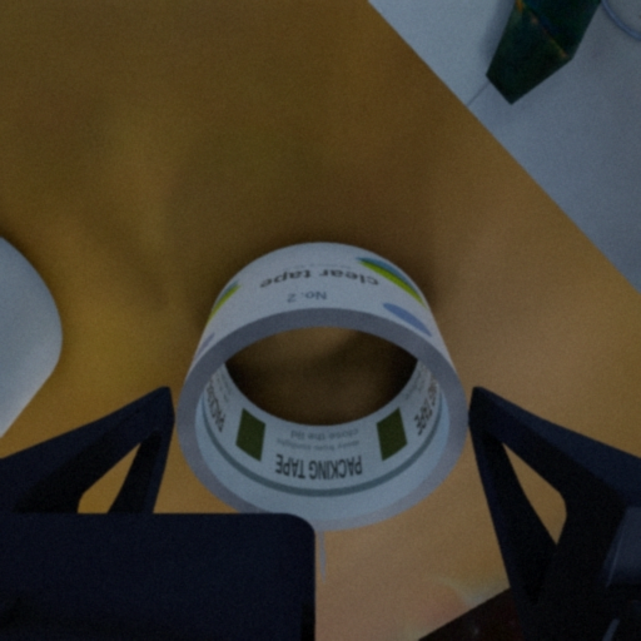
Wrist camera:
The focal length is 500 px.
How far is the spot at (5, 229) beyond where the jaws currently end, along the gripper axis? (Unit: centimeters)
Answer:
Roughly 2.8 centimeters.
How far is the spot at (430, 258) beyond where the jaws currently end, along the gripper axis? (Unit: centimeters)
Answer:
Roughly 3.0 centimeters.
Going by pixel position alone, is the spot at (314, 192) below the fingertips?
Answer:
No.
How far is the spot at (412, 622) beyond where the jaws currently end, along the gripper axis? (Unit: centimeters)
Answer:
Roughly 3.4 centimeters.
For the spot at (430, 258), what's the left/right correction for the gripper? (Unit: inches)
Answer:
Right by 1.5 inches.
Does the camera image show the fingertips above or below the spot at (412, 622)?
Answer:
Above.
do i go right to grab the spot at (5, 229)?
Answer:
No.
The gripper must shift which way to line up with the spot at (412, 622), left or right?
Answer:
Right.
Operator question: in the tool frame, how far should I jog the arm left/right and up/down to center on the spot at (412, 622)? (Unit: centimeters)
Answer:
Right by 5.2 centimeters, down by 18.3 centimeters.
